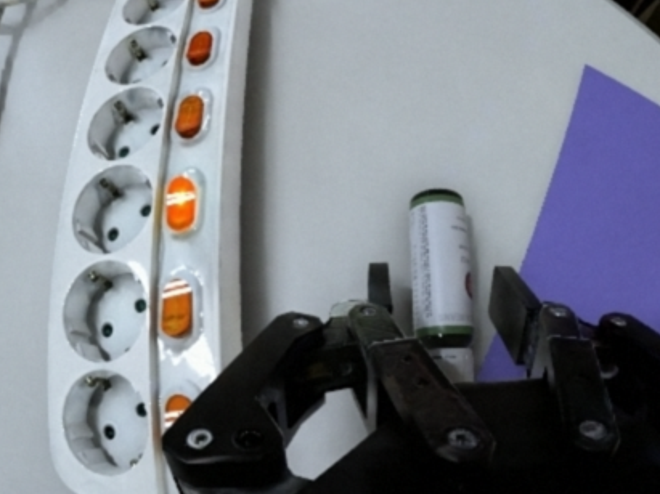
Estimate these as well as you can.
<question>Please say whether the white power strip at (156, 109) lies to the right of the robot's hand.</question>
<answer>no</answer>
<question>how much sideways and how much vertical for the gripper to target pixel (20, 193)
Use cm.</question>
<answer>left: 22.9, then up: 3.6</answer>
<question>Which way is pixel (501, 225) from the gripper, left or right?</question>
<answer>right</answer>
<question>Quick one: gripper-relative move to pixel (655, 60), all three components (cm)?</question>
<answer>right: 16.9, then up: 11.2, then forward: 11.8</answer>
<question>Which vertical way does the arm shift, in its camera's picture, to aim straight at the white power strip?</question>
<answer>up</answer>
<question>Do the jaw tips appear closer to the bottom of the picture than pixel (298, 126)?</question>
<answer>yes</answer>
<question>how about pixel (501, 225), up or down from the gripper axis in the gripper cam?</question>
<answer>up</answer>
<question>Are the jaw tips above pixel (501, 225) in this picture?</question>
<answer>no</answer>
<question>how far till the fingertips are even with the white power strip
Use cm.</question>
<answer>5.4</answer>
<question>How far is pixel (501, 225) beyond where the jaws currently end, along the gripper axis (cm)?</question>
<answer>3.7</answer>
